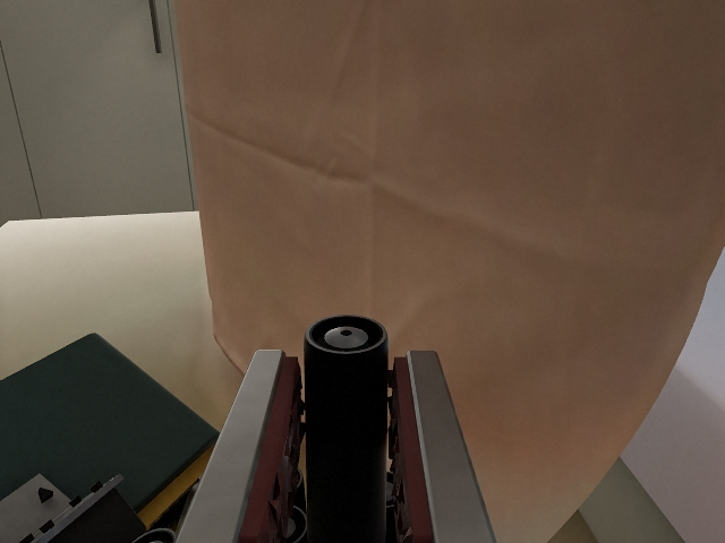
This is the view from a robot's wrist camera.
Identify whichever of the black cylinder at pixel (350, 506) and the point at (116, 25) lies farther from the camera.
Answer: point at (116, 25)
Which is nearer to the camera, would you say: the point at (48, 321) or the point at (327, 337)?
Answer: point at (327, 337)
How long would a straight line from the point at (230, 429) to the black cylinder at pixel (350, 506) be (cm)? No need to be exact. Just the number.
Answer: 3
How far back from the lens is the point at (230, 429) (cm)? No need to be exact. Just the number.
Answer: 8
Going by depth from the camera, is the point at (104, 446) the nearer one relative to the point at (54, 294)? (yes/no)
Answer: Yes.
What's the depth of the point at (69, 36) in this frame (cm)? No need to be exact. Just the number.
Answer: 171
